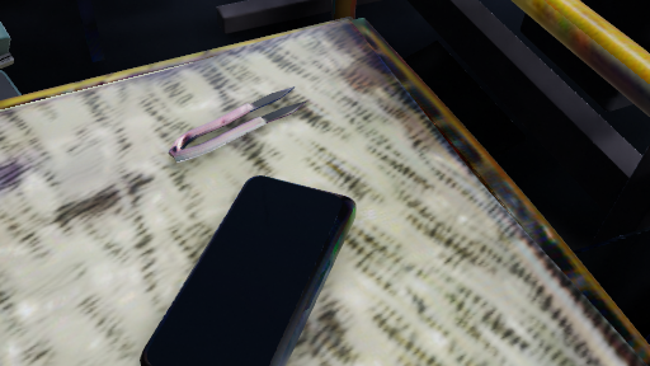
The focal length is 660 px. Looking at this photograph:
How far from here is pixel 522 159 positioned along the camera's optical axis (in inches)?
46.90

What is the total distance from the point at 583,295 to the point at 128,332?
0.249 metres

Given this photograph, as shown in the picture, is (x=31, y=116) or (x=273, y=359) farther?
(x=31, y=116)

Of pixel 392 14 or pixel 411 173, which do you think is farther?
pixel 392 14

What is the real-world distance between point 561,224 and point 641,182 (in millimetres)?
388

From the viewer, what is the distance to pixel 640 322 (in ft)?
2.668

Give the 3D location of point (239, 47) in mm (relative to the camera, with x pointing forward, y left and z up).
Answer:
(522, 68, 107)

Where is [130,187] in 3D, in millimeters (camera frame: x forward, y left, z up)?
(418, 124, -3)

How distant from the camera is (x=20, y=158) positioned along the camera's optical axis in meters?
0.433

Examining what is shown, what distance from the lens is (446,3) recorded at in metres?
1.134

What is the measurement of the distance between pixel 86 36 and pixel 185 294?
1045 mm

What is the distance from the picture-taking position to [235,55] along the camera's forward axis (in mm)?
516

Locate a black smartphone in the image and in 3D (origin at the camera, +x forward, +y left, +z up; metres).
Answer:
(246,276), at (0.358, 0.042, -0.051)

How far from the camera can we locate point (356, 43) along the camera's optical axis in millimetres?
527

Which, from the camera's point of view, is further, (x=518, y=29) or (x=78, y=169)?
(x=518, y=29)

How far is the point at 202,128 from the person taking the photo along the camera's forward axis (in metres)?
0.444

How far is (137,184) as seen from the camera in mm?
420

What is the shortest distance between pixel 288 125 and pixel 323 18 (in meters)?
1.043
